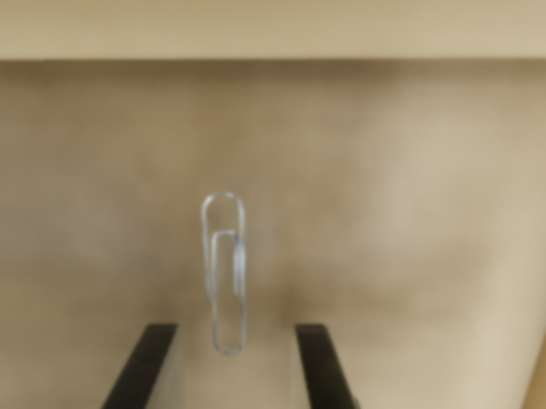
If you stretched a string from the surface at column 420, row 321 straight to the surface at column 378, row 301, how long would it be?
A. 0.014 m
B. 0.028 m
A.

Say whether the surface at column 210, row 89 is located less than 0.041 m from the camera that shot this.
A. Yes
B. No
B.

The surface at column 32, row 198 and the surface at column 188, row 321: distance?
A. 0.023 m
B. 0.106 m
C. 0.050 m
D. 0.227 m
C.

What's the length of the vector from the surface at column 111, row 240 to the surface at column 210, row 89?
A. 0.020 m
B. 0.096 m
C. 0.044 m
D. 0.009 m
C.

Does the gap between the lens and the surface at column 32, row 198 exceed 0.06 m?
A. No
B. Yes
B.

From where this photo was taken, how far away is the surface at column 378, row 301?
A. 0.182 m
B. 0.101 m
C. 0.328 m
B.

